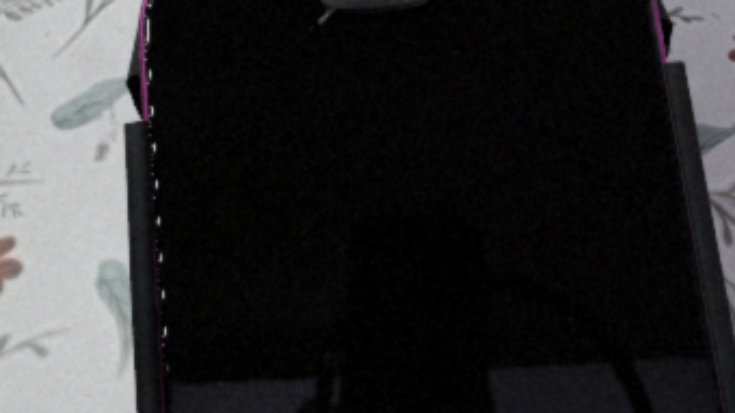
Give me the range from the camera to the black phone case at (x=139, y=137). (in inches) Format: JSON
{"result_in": 4.5}
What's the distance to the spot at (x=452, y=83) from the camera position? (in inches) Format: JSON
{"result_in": 4.5}
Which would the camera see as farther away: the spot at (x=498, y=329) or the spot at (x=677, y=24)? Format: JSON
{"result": "spot at (x=677, y=24)"}
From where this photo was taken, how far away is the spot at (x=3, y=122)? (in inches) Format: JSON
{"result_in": 10.5}
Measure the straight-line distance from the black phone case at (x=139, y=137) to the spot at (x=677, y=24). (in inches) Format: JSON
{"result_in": 7.9}
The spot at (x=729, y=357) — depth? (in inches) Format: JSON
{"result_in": 4.2}
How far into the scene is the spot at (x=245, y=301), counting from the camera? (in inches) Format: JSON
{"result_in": 4.5}
